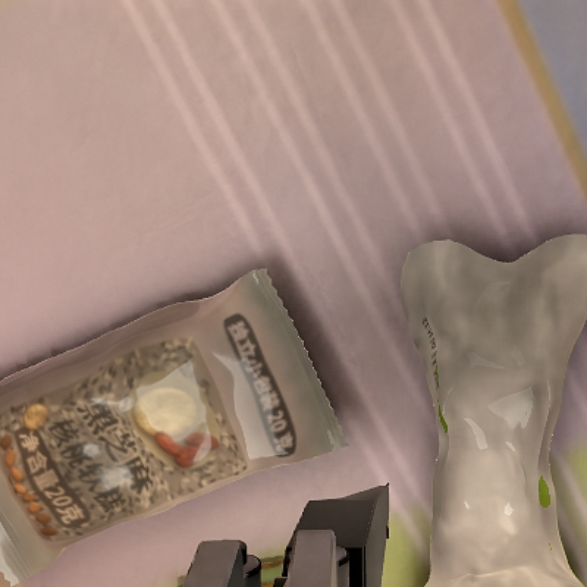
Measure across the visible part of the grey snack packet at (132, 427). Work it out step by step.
Actual size ≈ 4.0 cm
Endpoints: (96, 339), (167, 509)
Size in pixels = √((167 − 96)² + (509 − 339)²) = 184 px
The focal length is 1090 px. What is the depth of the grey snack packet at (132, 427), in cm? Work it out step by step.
Depth = focal length × actual size ÷ size in pixels = 1090 × 4.0 ÷ 184 = 23.7 cm
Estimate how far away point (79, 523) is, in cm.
23.7
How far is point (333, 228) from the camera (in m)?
0.24
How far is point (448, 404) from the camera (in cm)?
22.8
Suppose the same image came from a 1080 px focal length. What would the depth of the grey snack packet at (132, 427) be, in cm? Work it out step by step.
Depth = focal length × actual size ÷ size in pixels = 1080 × 4.0 ÷ 184 = 23.5 cm
